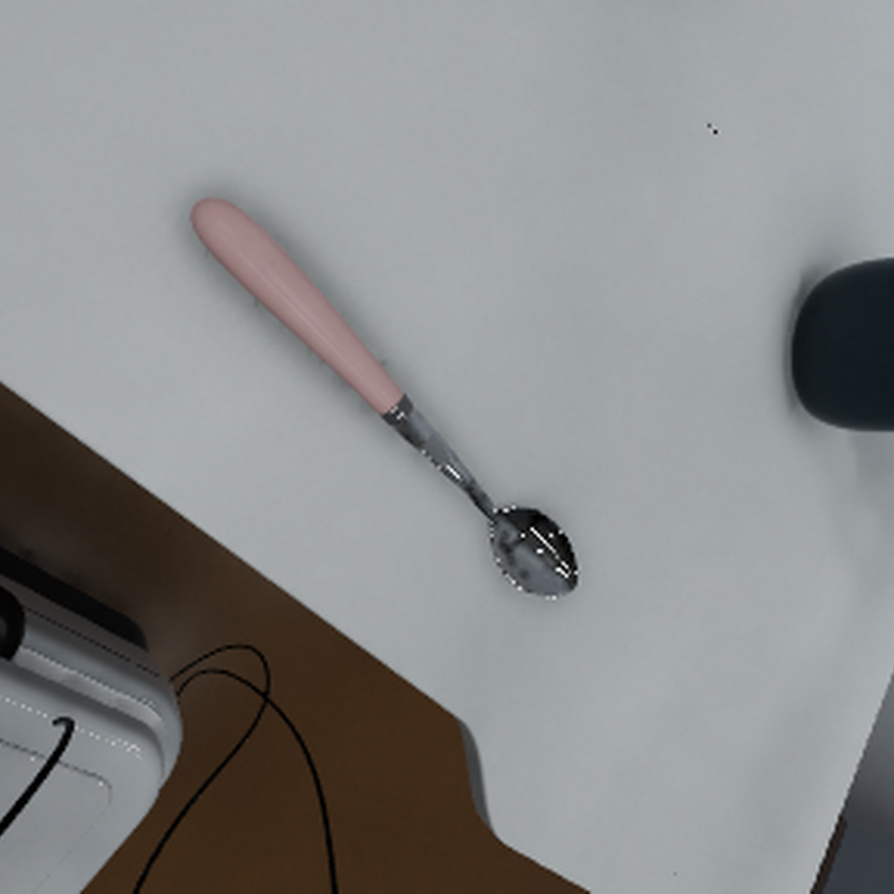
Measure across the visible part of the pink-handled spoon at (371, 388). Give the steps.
Physical size ~ 15.4 cm
Opposite edges: (192, 207), (573, 592)
Apparent size = sqrt((573 - 192)**2 + (592 - 207)**2) = 542 px
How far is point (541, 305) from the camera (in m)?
0.176
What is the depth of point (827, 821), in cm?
42.7
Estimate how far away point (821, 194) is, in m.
0.291
